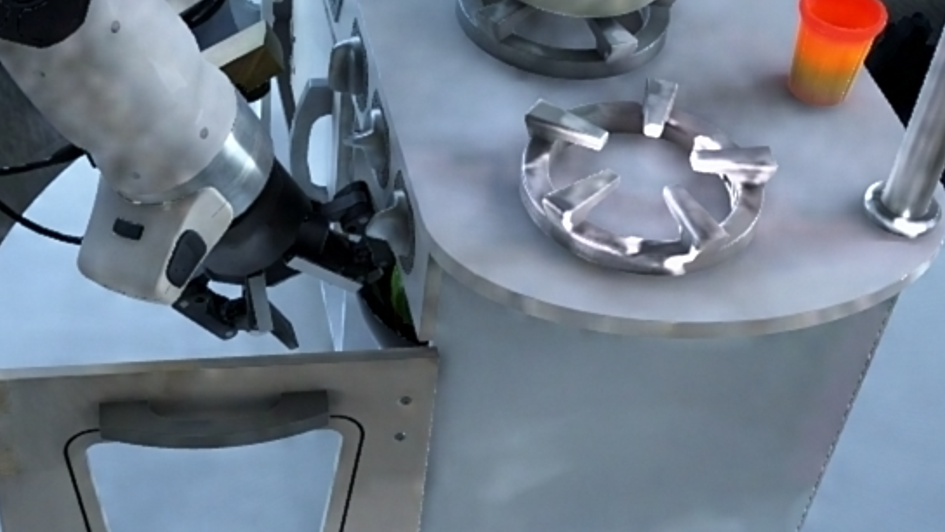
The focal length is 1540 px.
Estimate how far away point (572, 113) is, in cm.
86.3
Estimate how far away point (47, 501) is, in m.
0.896
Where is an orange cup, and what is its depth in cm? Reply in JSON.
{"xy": [836, 23], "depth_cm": 91.5}
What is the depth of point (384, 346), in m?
1.002
